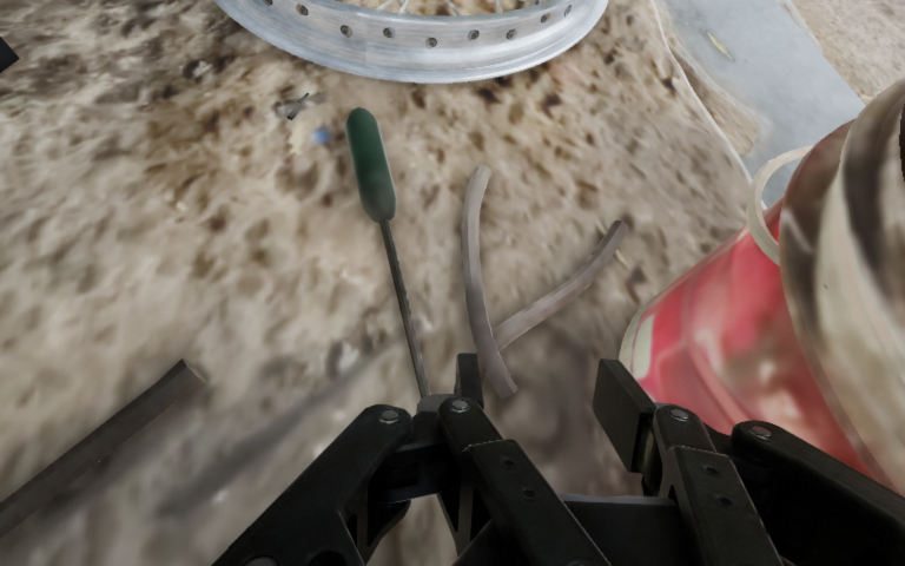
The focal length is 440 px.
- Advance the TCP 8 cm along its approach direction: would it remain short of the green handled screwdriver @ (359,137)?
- Yep.
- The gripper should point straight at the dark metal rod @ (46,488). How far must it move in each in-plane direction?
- Left by 22.8 cm and down by 7.5 cm.
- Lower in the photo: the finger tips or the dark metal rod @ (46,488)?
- The dark metal rod @ (46,488).
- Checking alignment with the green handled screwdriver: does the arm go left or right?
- Left.
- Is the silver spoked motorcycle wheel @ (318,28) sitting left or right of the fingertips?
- Left.
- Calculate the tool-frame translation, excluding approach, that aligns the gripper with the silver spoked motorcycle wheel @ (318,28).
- Left by 13.8 cm and up by 18.7 cm.
